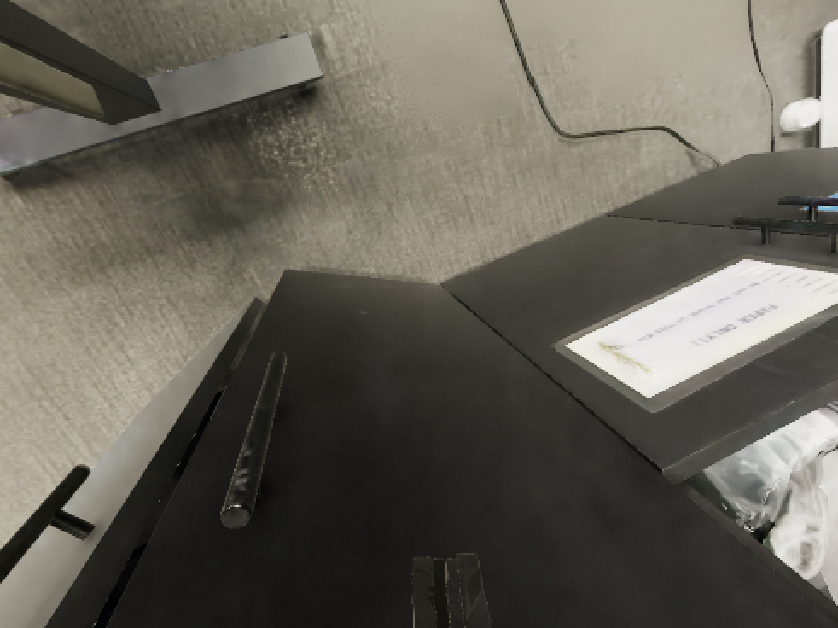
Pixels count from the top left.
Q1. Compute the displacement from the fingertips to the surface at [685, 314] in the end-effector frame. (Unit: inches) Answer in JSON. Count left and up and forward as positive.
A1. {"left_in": -11, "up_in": 2, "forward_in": 13}

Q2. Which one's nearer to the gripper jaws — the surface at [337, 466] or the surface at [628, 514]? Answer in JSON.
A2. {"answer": "surface at [337, 466]"}

